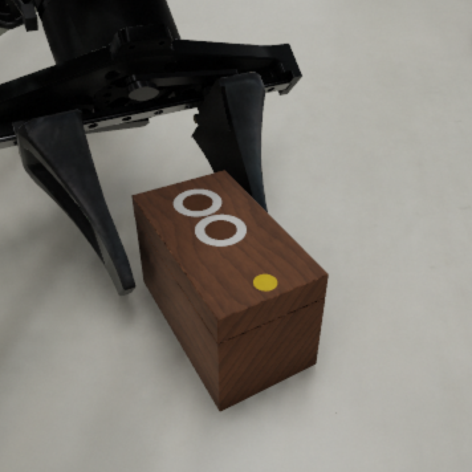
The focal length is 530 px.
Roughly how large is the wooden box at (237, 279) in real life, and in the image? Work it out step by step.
True span: about 8.8 cm
Opposite edges: (180, 182), (293, 375)
Apparent span = sqrt((293 - 180)^2 + (375 - 182)^2) = 224 px
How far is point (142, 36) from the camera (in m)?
0.203
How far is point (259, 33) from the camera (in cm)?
53.9
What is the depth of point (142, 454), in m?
0.174
